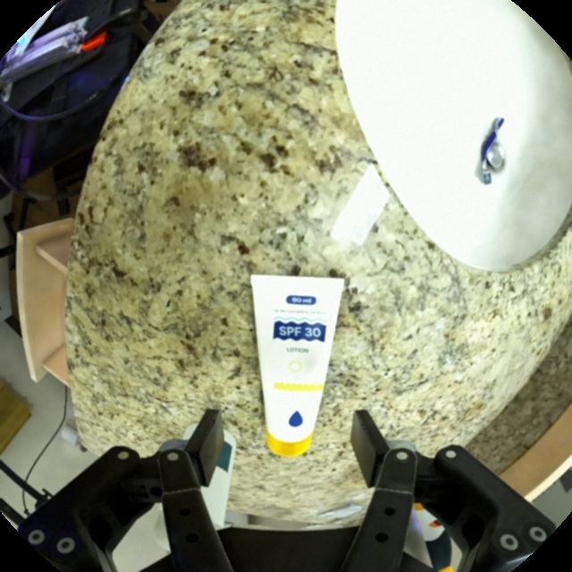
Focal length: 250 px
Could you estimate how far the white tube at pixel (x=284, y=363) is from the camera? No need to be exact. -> The camera is 17 centimeters from the white tube at pixel (x=284, y=363).
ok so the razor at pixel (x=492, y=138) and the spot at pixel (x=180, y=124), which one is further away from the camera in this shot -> The razor at pixel (x=492, y=138), I'd say.
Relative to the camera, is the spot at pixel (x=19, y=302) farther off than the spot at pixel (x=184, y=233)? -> yes
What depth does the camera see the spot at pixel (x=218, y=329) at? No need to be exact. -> Around 18 centimeters.
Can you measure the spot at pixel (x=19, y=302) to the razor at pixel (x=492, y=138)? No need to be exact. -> 74 centimeters or so.
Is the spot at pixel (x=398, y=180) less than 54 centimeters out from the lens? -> yes
